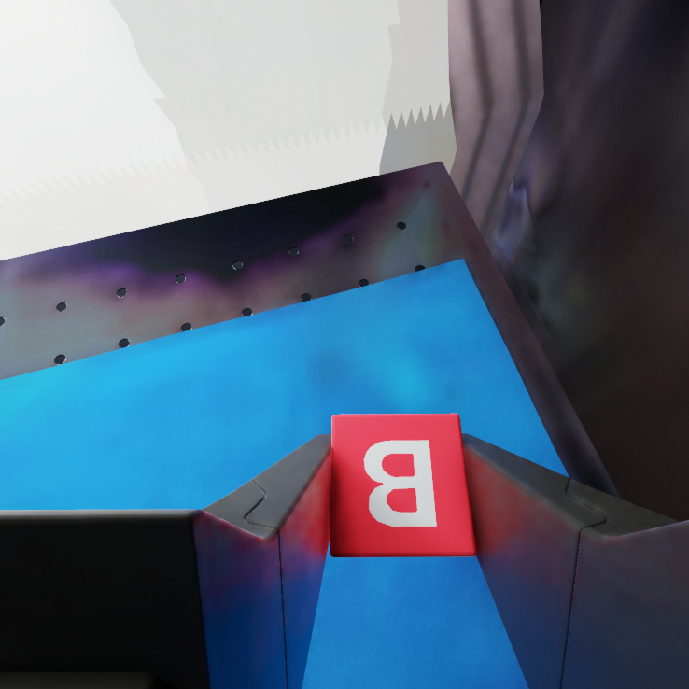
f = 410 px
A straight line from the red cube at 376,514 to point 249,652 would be 4.5 cm long.
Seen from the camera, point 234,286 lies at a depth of 21.0 cm.
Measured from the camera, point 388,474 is 9.0 cm away.
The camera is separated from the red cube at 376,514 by 8.6 cm.
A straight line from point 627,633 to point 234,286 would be 19.6 cm long.
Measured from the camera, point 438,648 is 14.0 cm away.
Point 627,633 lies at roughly 4.6 cm from the camera.
